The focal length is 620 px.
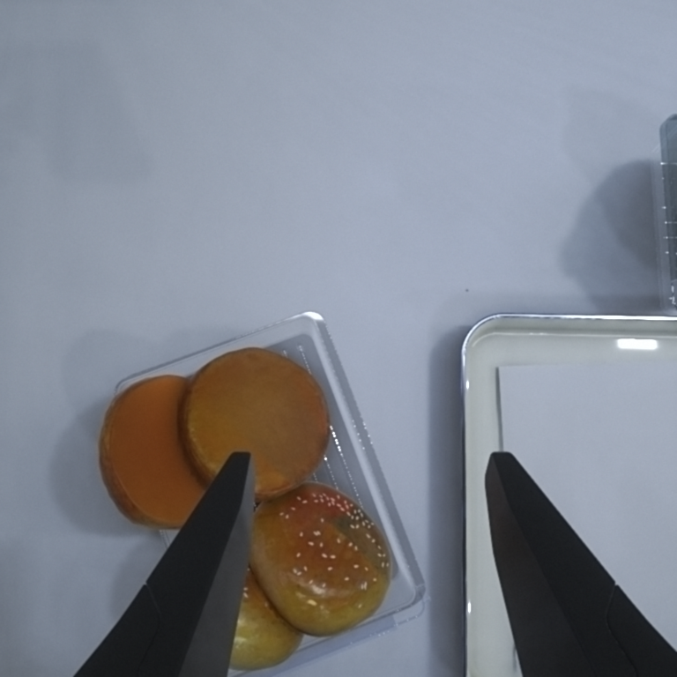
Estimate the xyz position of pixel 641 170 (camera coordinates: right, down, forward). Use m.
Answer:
(0.223, -0.124, 0.455)

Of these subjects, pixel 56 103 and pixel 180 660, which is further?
pixel 56 103

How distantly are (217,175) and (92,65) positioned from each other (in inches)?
4.99

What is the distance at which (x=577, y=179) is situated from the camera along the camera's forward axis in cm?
45.4

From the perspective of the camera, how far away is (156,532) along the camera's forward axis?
417 millimetres

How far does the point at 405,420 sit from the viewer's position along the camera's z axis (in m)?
0.43

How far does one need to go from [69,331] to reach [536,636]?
0.40 metres

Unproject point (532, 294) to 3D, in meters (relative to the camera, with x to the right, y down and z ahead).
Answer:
(0.139, -0.031, 0.442)

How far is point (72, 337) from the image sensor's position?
433 mm

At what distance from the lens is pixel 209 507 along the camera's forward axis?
113 mm

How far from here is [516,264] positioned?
0.45 m

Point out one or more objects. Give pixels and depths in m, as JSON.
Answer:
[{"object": "brown sesame hamburger bun", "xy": [347, 570], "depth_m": 0.352}, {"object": "brown plain bun", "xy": [236, 402], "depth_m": 0.385}]

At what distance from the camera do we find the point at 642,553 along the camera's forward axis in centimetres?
41.8

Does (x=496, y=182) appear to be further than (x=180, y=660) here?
Yes

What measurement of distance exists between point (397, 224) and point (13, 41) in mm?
315

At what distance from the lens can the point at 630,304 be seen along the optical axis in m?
0.44

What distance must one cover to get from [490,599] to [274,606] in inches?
6.20
